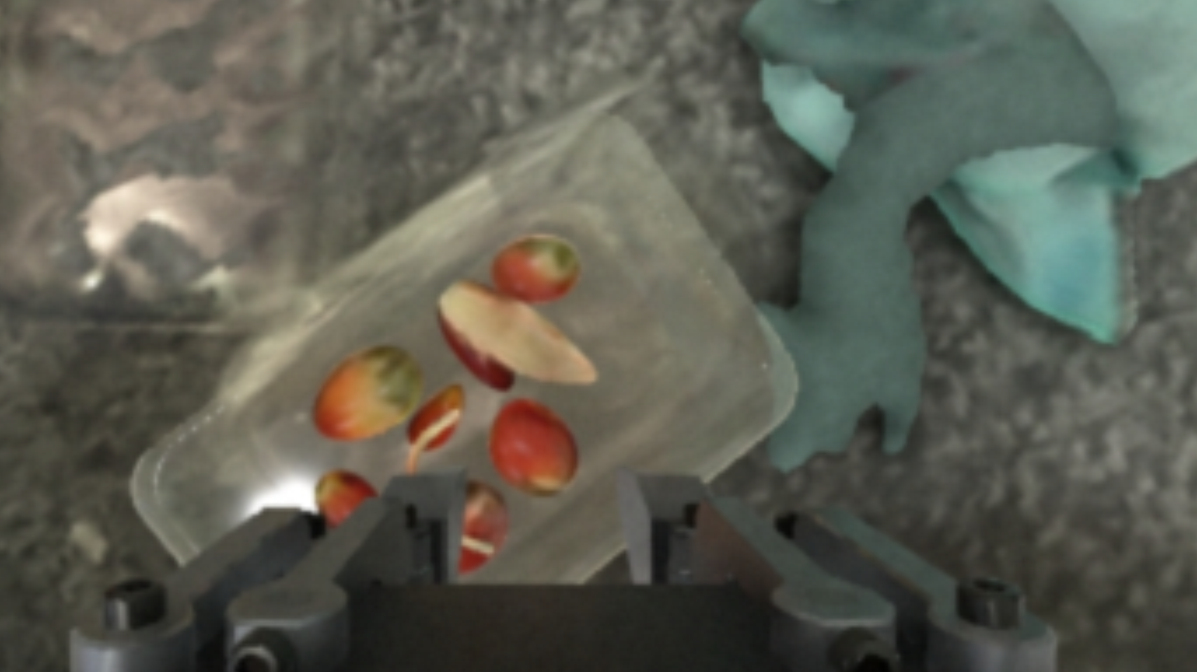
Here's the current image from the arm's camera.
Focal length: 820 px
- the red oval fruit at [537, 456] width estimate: 0.9 inches
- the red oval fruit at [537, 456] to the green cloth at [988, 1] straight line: 6.4 inches
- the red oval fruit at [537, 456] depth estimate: 8.2 inches
